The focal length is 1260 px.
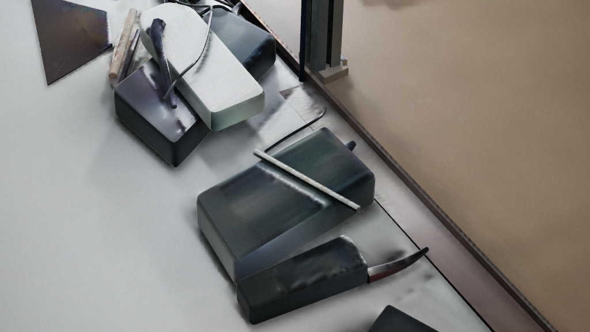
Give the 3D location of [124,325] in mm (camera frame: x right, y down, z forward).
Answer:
(-186, 174, 1370)

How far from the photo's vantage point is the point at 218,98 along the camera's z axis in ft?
5.108

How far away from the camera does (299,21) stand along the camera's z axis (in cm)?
180.5

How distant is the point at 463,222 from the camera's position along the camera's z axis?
1.476m

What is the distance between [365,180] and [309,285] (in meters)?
0.175

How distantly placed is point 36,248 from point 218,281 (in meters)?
0.221

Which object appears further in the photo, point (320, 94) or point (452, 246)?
point (320, 94)

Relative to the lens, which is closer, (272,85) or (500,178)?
(500,178)

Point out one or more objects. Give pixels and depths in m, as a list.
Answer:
- white stick [325,191]: 1.463 m
- black rounded box [268,292]: 1.368 m

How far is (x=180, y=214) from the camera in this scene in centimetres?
151.0

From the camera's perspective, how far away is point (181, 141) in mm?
1556

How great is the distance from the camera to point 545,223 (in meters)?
1.474

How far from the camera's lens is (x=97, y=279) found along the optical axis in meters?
1.424

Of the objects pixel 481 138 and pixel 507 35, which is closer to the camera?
pixel 481 138

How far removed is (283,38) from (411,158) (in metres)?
0.312

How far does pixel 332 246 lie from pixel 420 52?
42.9 centimetres

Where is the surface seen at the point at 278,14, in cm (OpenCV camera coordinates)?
(-2.5, -22.0, 181.9)

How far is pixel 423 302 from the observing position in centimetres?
140.0
